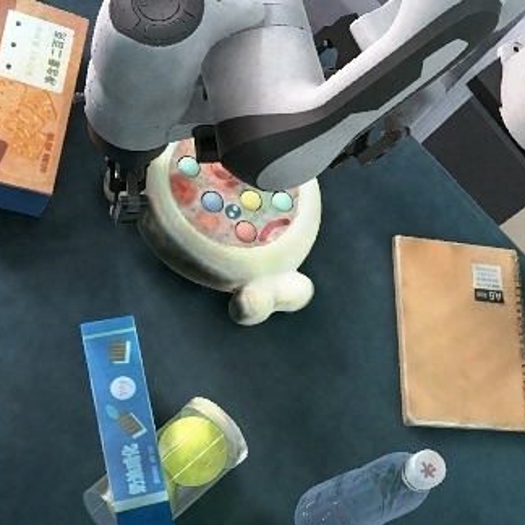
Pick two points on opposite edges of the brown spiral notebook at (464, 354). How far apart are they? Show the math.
Physical span ≈ 20.9 cm
Edges: (458, 243), (469, 429)
Span in pixels = √((469 − 458)² + (429 − 243)²) = 186 px
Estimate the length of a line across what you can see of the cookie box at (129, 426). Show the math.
Physical span ≈ 4.6 cm
Edges: (100, 433), (153, 422)
Span in pixels = √((153 − 100)² + (433 − 422)²) = 54 px
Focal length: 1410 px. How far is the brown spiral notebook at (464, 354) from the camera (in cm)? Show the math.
Distance = focal length × physical span / span in pixels = 1410 × 20.9 / 186 = 158.4 cm
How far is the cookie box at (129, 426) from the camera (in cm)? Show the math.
Distance = focal length × physical span / span in pixels = 1410 × 4.6 / 54 = 120.1 cm
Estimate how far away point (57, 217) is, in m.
1.36
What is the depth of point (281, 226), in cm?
140.6
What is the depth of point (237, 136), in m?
1.10
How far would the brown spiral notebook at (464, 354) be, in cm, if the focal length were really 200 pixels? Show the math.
Distance = focal length × physical span / span in pixels = 200 × 20.9 / 186 = 22.5 cm
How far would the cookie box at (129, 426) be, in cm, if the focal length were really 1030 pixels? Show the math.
Distance = focal length × physical span / span in pixels = 1030 × 4.6 / 54 = 87.7 cm
